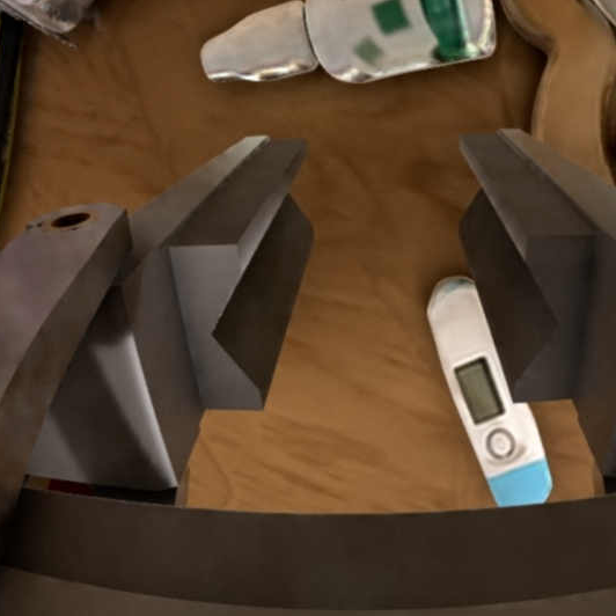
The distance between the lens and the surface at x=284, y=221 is 0.101 meters.
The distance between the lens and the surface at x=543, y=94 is 0.129 meters.
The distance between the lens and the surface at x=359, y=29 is 0.121 meters.
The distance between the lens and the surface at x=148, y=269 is 0.054 meters.
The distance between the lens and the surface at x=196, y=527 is 0.024 meters.
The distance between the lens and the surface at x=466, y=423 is 0.156 meters.
